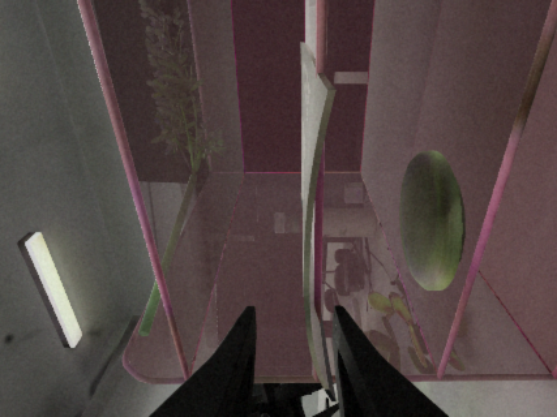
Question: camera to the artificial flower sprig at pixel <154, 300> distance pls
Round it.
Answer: 20 cm

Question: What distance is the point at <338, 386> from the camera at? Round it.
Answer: 12 cm

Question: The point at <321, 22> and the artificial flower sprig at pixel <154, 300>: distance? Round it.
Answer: 16 cm

